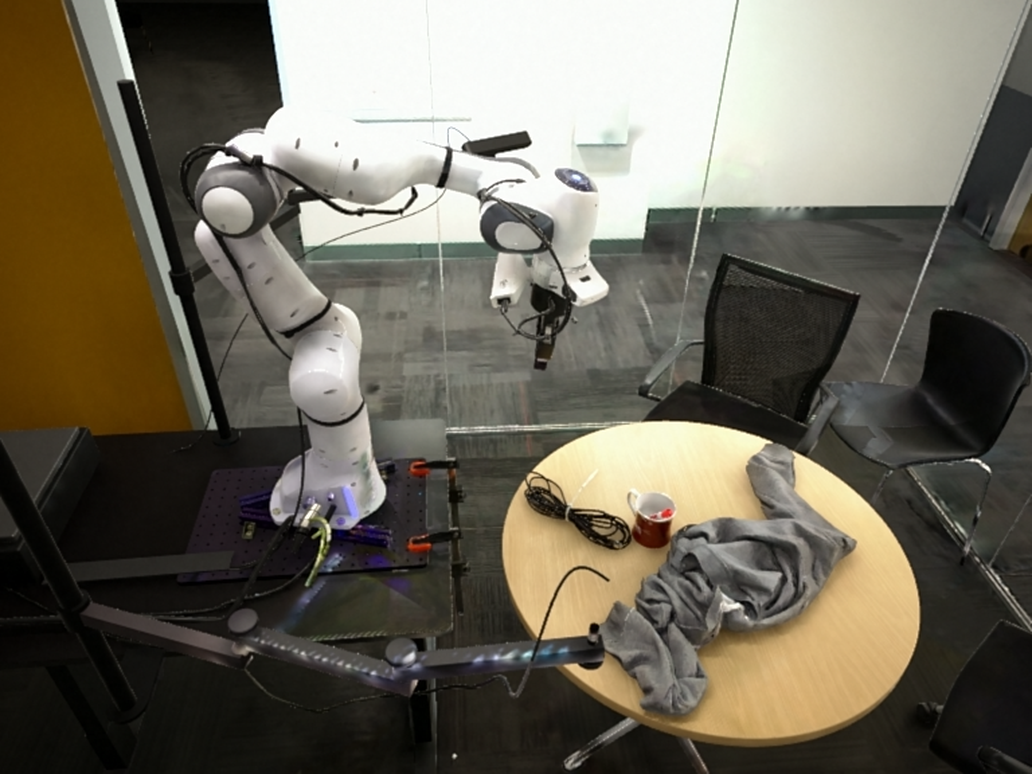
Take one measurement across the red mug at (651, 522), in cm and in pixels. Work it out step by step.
Physical size ≈ 12.7 cm
Edges: (651, 491), (651, 547)
Apparent size = 547 - 491 = 56 px
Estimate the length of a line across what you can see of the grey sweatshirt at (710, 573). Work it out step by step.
Physical size ≈ 28.1 cm
Edges: (672, 535), (765, 628)
Apparent size = √((765 - 672)² + (628 - 535)²) = 132 px
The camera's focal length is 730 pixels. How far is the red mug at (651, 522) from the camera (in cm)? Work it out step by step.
Depth = focal length · physical size / apparent size = 730 · 12.7 / 56 = 165.6 cm
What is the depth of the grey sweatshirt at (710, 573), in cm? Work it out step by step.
Depth = focal length · physical size / apparent size = 730 · 28.1 / 132 = 155.4 cm
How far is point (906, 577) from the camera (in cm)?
161.0
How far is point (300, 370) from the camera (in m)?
1.169
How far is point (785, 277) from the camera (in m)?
2.382
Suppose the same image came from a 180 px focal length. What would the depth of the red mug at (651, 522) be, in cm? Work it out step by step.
Depth = focal length · physical size / apparent size = 180 · 12.7 / 56 = 40.8 cm
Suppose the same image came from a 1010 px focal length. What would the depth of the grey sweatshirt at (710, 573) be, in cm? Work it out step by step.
Depth = focal length · physical size / apparent size = 1010 · 28.1 / 132 = 215.0 cm
